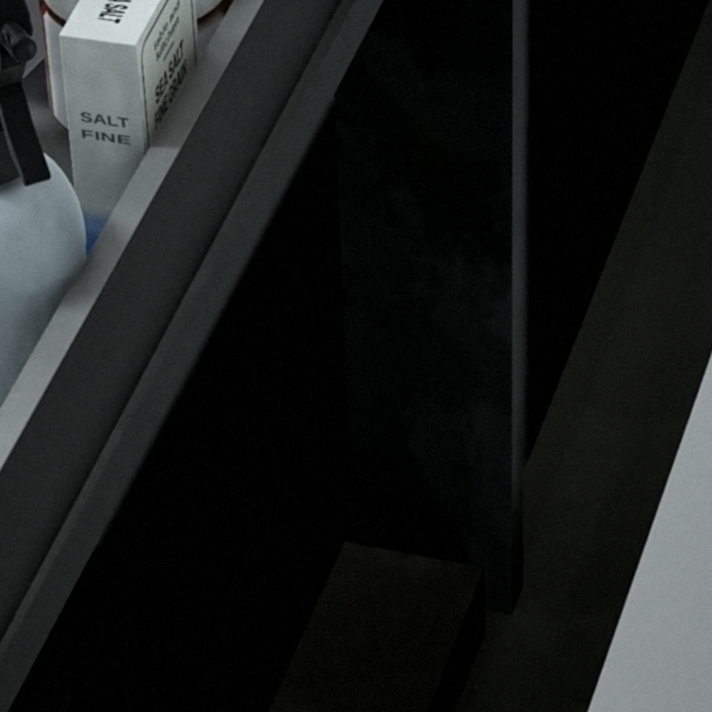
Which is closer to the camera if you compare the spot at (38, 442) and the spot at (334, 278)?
The spot at (38, 442).
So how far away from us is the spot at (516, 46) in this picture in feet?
9.0 feet.
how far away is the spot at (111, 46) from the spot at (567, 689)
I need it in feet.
4.1 feet.
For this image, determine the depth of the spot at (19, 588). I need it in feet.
6.0 feet.
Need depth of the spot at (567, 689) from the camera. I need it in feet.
10.0 feet.
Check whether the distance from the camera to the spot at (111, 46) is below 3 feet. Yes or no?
No.
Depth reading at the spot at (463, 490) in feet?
10.0 feet.
